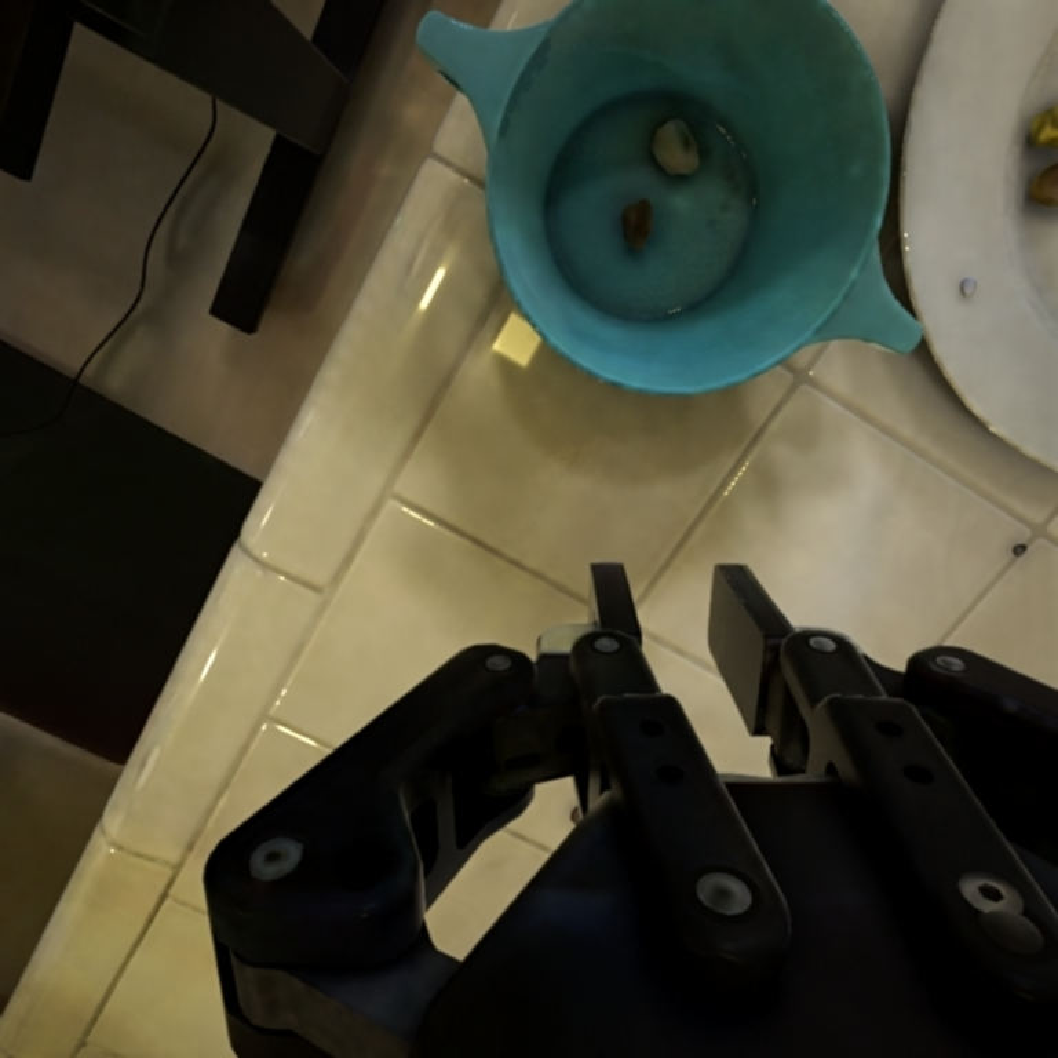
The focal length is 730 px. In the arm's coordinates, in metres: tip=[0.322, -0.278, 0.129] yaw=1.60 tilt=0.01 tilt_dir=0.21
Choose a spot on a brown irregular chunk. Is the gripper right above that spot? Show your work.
Brown irregular chunk: pixel (634, 226)
Going straight down, the gripper lands at: (614, 482)
Gap right in the picture: about 0.001 m
Gap up in the picture: about 0.086 m
Picture right, in the arm's axes = (cos(yaw), sin(yaw)) = (cos(1.60), sin(1.60)) = (-0.029, 1.000)
Picture up, in the arm's axes = (-sin(yaw), cos(yaw)) = (-1.000, -0.029)
Move = gap right * picture right + gap up * picture up = 0.001 * (-0.029, 1.000) + 0.086 * (-1.000, -0.029) = (-0.086, -0.001) m
Target = tip + move = (0.322, -0.278) + (-0.086, -0.001) = (0.236, -0.279) m
Length of the move = sqrt((-0.086)^2 + (-0.001)^2) = 0.086 m
Lined up (within 0.02 m)? 0.086 >= 0.02, so no
